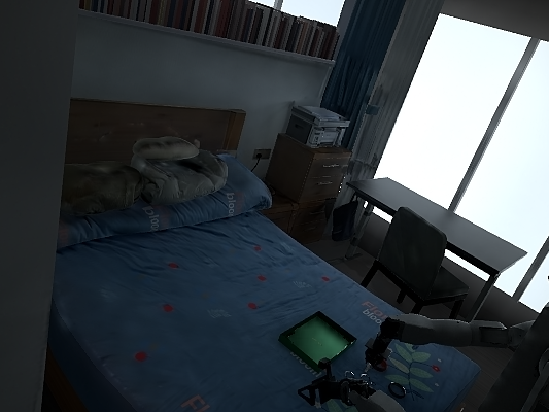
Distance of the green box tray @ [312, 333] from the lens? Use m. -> 2.01
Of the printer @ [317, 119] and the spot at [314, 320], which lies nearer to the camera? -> spot at [314, 320]
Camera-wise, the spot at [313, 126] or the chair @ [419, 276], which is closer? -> chair @ [419, 276]
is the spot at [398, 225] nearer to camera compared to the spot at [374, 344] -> Nope
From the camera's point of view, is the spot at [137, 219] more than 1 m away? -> Yep
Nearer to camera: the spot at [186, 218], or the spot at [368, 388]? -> spot at [368, 388]
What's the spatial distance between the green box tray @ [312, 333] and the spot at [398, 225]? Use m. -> 1.15
